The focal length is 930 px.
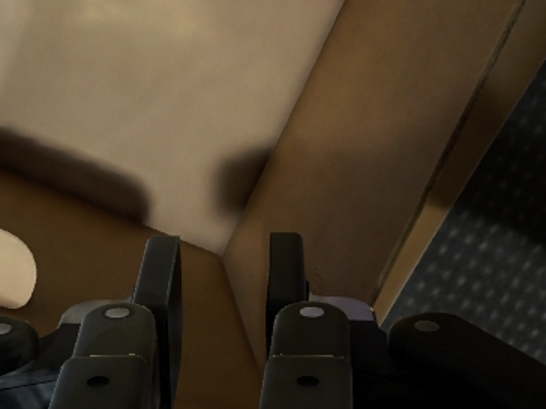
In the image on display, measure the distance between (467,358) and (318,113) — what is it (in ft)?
1.19

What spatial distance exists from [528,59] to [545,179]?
612 millimetres

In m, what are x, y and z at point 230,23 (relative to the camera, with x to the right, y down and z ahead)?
(-0.025, -0.105, 0.539)

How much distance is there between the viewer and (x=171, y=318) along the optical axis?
172 millimetres

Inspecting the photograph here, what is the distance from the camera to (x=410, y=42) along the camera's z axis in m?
0.39

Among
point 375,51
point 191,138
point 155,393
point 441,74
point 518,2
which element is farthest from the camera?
point 191,138

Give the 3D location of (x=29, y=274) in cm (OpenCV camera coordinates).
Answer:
(-9.2, 2.7, 35.1)

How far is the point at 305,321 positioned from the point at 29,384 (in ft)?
0.15

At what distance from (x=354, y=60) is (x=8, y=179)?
20.6 centimetres

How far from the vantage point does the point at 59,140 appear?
0.54 meters

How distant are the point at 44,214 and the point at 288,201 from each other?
0.424ft

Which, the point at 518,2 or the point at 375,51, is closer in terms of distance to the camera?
the point at 518,2

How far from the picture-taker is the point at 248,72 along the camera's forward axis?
54.7 cm

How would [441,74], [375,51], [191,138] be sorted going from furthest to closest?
[191,138], [375,51], [441,74]

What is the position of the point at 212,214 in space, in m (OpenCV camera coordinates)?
(-0.037, 0.006, 0.565)

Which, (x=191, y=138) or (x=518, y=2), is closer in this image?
(x=518, y=2)

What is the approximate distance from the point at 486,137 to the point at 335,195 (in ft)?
0.96

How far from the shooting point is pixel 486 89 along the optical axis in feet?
2.10

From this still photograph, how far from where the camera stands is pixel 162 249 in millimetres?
187

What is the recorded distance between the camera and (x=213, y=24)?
538mm

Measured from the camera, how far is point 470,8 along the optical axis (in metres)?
0.34

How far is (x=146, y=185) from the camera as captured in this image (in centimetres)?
55.5
